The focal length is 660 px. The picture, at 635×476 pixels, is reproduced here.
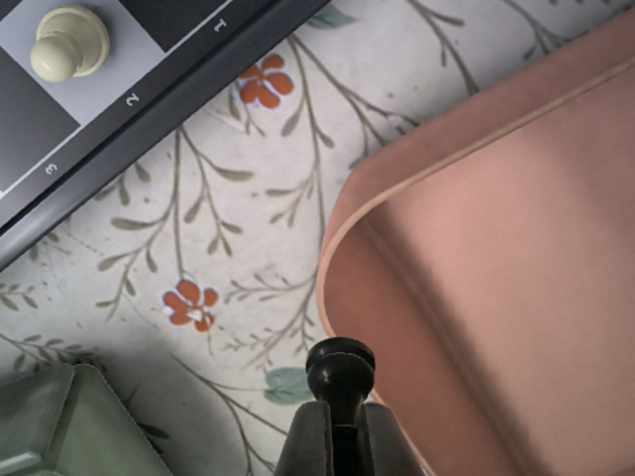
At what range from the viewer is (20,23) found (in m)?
0.146

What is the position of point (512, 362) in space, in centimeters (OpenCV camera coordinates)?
(6.8, 4.3, 22.9)

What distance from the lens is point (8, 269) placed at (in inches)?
7.82

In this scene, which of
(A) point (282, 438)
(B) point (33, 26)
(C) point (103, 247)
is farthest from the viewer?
(A) point (282, 438)

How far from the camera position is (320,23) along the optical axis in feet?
0.567

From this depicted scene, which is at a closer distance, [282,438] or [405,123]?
[405,123]

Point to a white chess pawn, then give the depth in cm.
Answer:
(70,54), 13.0 cm

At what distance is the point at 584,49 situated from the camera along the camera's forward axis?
159mm

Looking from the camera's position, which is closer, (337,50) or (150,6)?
(150,6)

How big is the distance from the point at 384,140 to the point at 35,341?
0.127m

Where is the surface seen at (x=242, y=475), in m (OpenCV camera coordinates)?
(-0.028, 0.089, 0.248)

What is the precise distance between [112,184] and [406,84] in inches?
3.44

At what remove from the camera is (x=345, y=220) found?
0.505 feet

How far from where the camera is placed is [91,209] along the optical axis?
0.192 m

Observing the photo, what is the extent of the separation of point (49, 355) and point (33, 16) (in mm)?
113

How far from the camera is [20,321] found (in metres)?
0.208

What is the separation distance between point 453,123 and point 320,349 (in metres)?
0.077

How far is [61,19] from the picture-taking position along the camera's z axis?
14.0 cm
